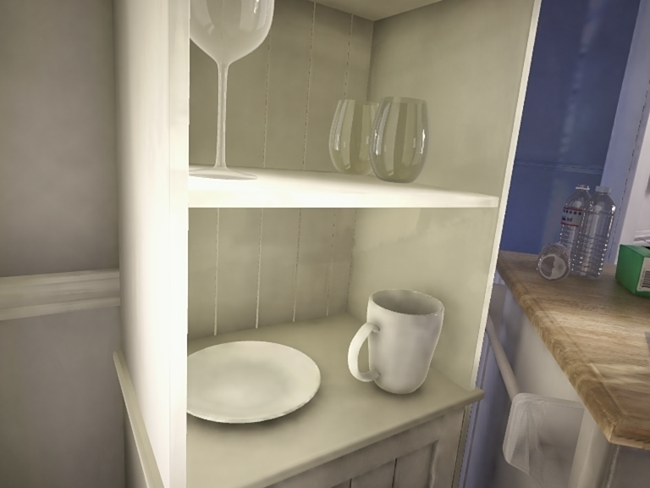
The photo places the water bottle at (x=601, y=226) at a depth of 840 mm.
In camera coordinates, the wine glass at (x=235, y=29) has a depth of 363 mm.
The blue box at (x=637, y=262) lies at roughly 782 mm from the camera.
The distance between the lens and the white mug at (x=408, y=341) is 481 mm.
